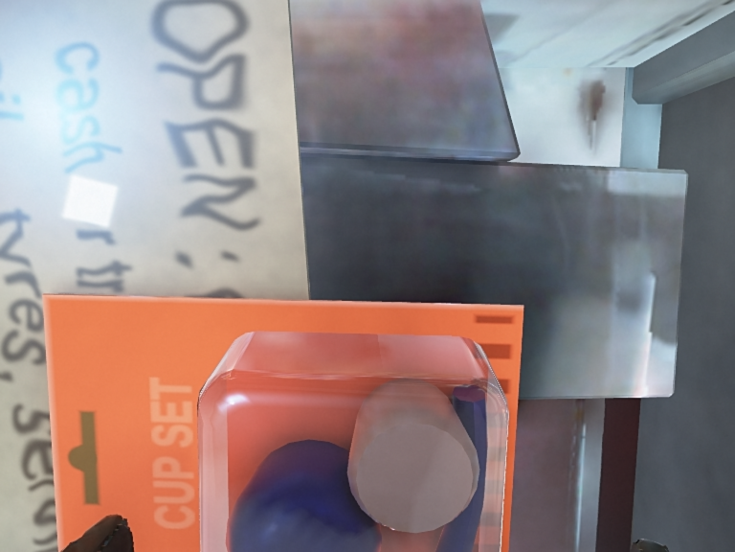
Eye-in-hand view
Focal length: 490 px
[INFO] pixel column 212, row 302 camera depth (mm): 123
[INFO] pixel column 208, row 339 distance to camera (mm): 124
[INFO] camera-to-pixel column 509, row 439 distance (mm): 126
